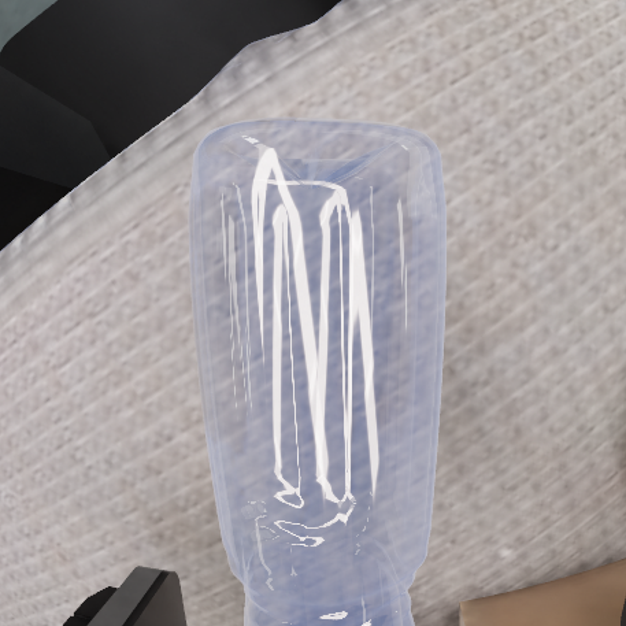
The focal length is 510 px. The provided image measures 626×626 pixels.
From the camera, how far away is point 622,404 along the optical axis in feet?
0.514

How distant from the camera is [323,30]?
0.148 metres

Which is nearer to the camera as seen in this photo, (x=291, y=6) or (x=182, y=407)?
(x=182, y=407)

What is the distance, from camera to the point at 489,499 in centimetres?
16.1

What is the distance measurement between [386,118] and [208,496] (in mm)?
137

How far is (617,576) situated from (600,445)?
0.178ft

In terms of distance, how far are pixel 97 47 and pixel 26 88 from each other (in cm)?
36.2

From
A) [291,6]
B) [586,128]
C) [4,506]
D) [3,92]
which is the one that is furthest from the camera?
[291,6]

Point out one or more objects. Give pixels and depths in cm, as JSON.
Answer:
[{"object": "clear bottle", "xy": [280, 418], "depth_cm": 9.9}]

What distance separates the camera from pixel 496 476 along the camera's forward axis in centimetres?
16.0

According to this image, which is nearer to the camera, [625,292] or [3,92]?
[625,292]

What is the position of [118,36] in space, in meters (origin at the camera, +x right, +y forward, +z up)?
(-0.328, 0.701, 0.436)

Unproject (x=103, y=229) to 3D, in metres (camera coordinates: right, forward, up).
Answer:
(-0.069, 0.156, 0.026)

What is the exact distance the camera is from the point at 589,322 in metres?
0.154

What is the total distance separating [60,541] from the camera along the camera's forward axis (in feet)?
0.552

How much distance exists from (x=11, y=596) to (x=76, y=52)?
807mm

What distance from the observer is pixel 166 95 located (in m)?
0.708

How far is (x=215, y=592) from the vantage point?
0.168 m
